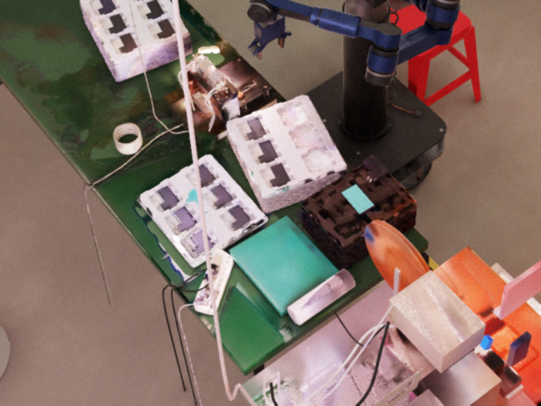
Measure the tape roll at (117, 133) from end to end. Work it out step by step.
Actual size ≈ 10.5 cm
Edge pixels: (124, 123), (131, 154)
Apparent size = √((131 - 124)² + (154 - 123)²) = 32 px
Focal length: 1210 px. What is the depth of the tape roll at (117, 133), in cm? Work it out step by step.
Distance = focal length × actual size / apparent size = 1210 × 10.5 / 32 = 397.0 cm
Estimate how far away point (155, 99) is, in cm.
405.1
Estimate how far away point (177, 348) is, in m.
4.385
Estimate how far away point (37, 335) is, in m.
4.446
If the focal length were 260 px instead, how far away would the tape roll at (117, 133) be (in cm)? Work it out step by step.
Distance = focal length × actual size / apparent size = 260 × 10.5 / 32 = 85.3 cm
